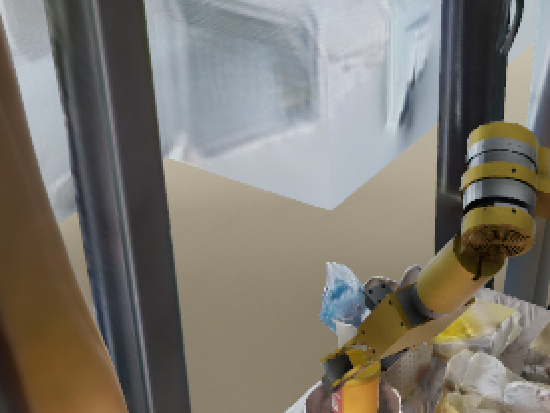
If I drew a straight line from the opened tissue bag seen at (469, 382) to point (547, 384), how long would it be? Answer in feet.
=> Around 0.4ft.
Say how much deeper point (533, 376) sits than point (370, 354). Answer in feet.
=> Around 0.8ft.
i need the depth for point (527, 402)
Answer in feet.
=> Around 4.5ft.
Camera-to-opened tissue bag seen at (469, 382) range? Answer in feet.
=> Around 4.7ft.
Where along the depth axis is point (547, 384), counting from the camera? Answer in feet.
=> Around 4.9ft.
